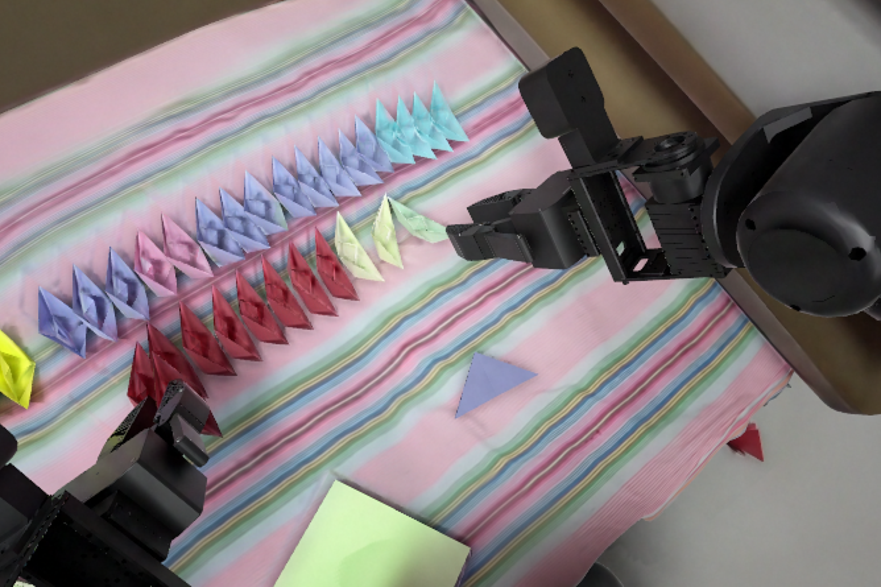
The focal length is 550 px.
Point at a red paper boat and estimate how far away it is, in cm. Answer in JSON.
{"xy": [209, 359], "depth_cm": 53.0}
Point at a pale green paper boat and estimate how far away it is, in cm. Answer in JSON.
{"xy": [387, 231], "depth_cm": 58.6}
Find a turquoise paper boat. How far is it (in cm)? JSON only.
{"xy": [450, 124], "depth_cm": 65.2}
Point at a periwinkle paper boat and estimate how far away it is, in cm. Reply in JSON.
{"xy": [317, 198], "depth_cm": 58.7}
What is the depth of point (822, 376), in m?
0.57
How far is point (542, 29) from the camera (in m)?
0.61
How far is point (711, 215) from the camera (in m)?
0.33
